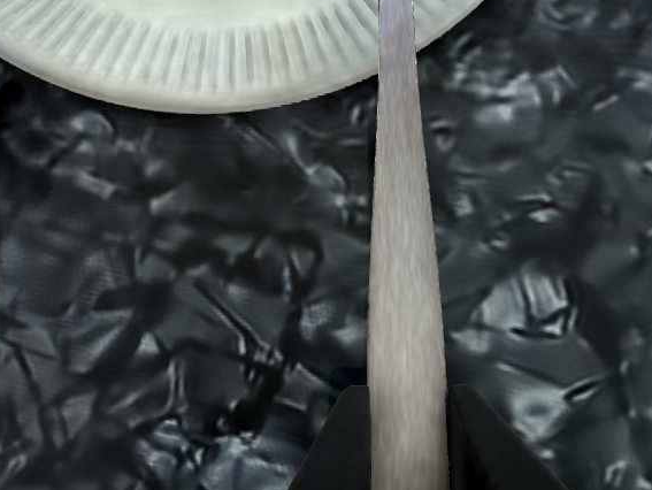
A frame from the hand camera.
please estimate depth for the surface at (362, 477)
A: 3.7cm B: 1.7cm C: 17.3cm D: 8.0cm
D: 8.0cm
From where this photo was taken, how far away is the surface at (321, 135)?
A: 43.4cm B: 30.0cm C: 14.4cm D: 20.8cm
D: 20.8cm
How far into the scene is the surface at (538, 461), counting from the camera?
A: 5.3cm B: 8.3cm
B: 8.3cm
Find the distance between the surface at (362, 477) and the surface at (445, 315).
A: 7.8cm B: 12.1cm
B: 12.1cm
